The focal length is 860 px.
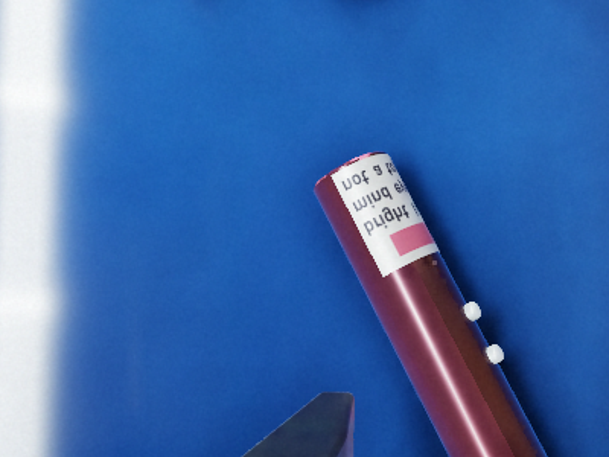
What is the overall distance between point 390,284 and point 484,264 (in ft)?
0.068

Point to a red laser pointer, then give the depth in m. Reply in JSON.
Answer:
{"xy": [402, 285], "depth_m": 0.123}

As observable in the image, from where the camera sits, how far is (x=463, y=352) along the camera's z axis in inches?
4.74

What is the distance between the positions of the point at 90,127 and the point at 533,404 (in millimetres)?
83

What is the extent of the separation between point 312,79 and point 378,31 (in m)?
0.014

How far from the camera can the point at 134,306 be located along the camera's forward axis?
137 mm

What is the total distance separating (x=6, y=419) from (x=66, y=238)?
0.094 ft

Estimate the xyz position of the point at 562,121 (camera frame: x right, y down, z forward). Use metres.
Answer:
(0.043, -0.018, 0.139)

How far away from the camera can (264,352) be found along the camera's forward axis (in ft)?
0.441

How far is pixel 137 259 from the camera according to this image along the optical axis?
0.138m

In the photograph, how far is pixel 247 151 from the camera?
141 millimetres

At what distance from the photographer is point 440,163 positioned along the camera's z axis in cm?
13.9

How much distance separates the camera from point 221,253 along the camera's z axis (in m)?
0.138

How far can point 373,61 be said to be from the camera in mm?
143

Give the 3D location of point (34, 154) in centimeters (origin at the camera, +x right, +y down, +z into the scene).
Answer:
(-4.3, -1.2, 14.2)
